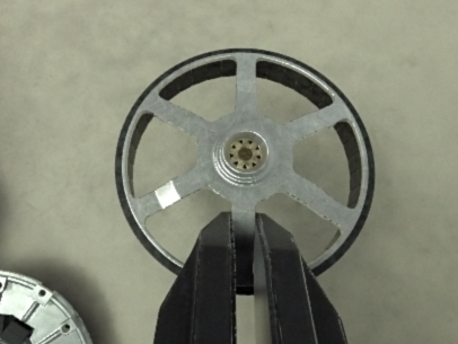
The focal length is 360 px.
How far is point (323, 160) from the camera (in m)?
0.185
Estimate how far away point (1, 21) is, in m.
0.221
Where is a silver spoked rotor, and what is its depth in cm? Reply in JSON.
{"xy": [245, 170], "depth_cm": 11.0}
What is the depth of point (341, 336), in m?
0.072
